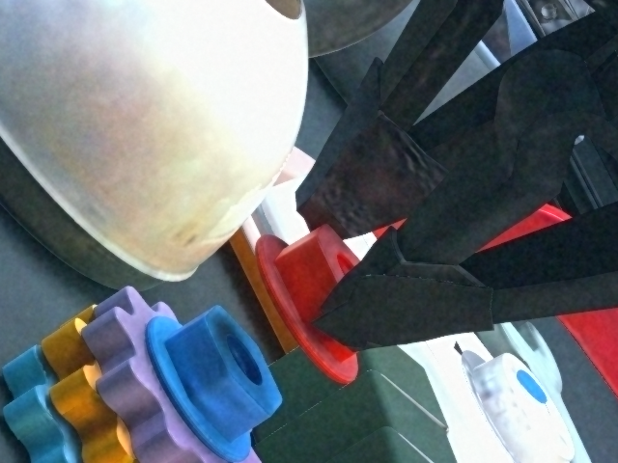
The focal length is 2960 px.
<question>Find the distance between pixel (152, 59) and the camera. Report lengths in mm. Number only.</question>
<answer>652</answer>
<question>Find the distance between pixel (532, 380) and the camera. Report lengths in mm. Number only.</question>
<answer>825</answer>
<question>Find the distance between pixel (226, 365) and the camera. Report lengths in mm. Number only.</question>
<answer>590</answer>
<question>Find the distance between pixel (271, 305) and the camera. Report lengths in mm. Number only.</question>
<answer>783</answer>
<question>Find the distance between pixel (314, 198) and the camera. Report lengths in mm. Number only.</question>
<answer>598</answer>
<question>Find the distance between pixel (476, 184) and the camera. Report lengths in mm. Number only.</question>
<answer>548</answer>
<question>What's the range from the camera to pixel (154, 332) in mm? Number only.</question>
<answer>598</answer>
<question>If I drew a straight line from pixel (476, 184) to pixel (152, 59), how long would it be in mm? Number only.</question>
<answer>126</answer>
